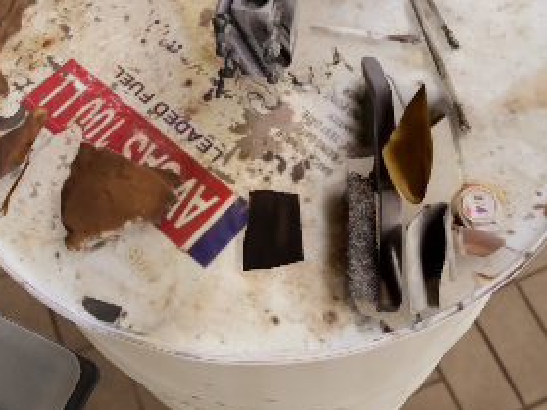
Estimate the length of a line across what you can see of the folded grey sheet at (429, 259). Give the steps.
True size ≈ 8.0 cm
Edge pixels: (426, 204), (433, 307)
Size in the image = √((433 − 426)² + (307 − 204)²) = 103 px
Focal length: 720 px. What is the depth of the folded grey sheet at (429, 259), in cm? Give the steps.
Distance = focal length × true size ÷ size in the image = 720 × 8.0 ÷ 103 = 55.9 cm
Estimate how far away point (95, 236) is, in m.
0.570
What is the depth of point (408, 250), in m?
0.534
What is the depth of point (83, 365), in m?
1.291
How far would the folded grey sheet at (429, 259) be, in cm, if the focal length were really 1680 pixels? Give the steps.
Distance = focal length × true size ÷ size in the image = 1680 × 8.0 ÷ 103 = 130.5 cm
